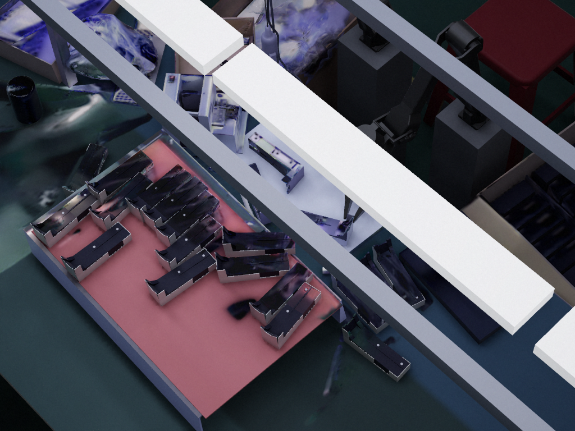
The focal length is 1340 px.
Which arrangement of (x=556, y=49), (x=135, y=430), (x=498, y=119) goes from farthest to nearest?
1. (x=556, y=49)
2. (x=135, y=430)
3. (x=498, y=119)

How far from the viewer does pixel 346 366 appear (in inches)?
116.84

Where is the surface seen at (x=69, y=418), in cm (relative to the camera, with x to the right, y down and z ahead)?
(-47.3, 44.2, 292.4)

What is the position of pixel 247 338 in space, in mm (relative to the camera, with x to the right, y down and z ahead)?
(-85, 263, 2886)

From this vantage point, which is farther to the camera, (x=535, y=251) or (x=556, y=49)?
(x=556, y=49)

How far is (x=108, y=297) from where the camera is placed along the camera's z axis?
294.7 centimetres

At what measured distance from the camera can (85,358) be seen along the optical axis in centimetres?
299.7

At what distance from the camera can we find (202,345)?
2879 millimetres

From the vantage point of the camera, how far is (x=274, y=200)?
5.936 feet

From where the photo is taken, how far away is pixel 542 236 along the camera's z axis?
10.554ft

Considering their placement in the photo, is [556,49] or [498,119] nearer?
[498,119]

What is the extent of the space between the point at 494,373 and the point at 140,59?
1.172m

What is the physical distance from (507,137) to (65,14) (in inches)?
64.12

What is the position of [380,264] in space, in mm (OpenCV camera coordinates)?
(213, 112, 3061)

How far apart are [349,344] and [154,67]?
2.948ft

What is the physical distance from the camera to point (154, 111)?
1901 millimetres

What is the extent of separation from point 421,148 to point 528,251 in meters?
0.994

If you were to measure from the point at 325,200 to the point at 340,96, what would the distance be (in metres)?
0.536

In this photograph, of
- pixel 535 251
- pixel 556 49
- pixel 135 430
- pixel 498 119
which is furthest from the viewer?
pixel 556 49

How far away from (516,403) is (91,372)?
1516 mm

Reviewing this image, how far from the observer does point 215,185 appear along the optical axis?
3092mm

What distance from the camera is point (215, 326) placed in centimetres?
290.2
